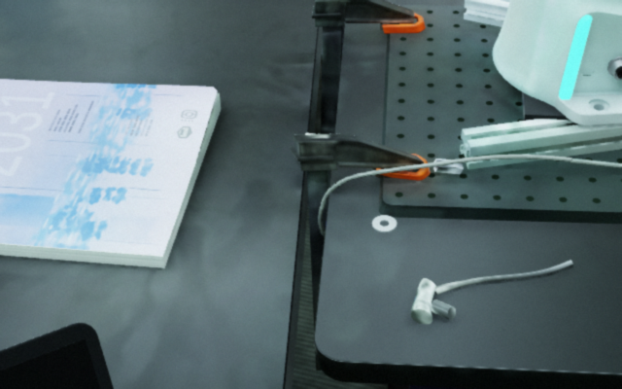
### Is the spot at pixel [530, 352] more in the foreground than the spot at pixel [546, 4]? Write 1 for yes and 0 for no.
1

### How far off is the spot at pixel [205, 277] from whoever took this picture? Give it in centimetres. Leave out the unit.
82.7

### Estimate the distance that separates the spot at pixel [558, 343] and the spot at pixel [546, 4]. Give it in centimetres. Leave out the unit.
27.8

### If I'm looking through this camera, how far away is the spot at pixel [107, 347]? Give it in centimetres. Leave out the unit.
77.5

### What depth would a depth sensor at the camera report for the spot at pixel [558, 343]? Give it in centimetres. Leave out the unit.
73.4

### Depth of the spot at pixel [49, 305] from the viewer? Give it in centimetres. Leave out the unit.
80.9

